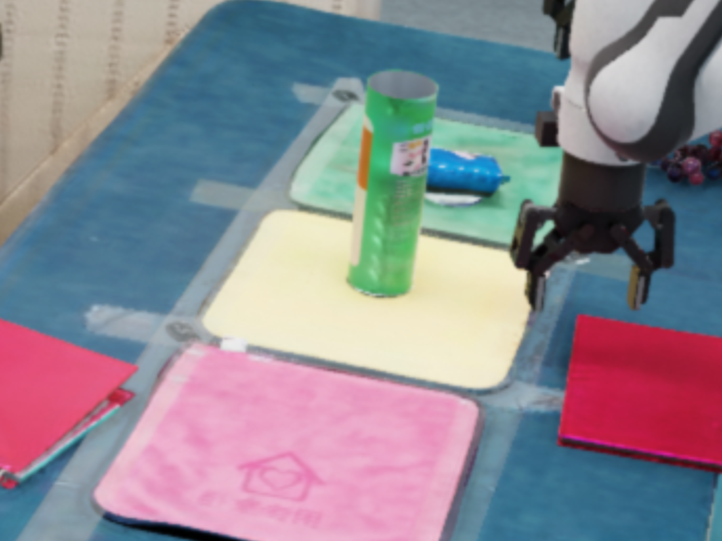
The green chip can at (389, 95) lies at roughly 2.05 meters from the camera.
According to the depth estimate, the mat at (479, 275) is 2.14 meters from the camera.
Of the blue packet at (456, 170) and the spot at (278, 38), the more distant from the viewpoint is the spot at (278, 38).
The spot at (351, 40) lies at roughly 2.65 meters from the camera.
